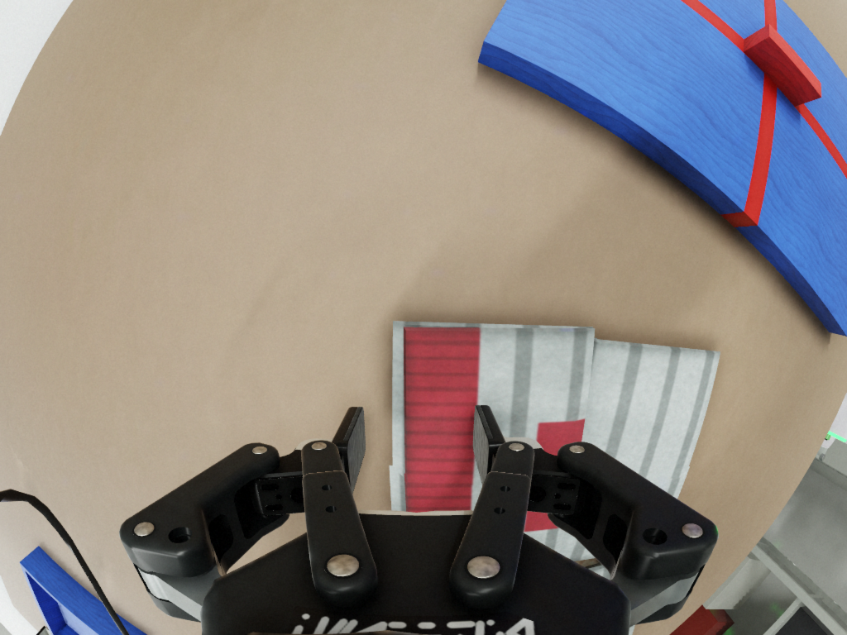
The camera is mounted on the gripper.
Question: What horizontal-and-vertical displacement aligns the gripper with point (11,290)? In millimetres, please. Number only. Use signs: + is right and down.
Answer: [-324, -67]

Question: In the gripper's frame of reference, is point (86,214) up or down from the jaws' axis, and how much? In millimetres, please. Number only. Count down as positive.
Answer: -110

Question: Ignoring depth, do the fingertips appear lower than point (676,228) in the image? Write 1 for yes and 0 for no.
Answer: 1

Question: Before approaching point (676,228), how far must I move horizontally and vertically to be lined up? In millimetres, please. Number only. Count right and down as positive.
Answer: [136, -93]

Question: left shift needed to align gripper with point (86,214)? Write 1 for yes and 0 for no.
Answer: 1

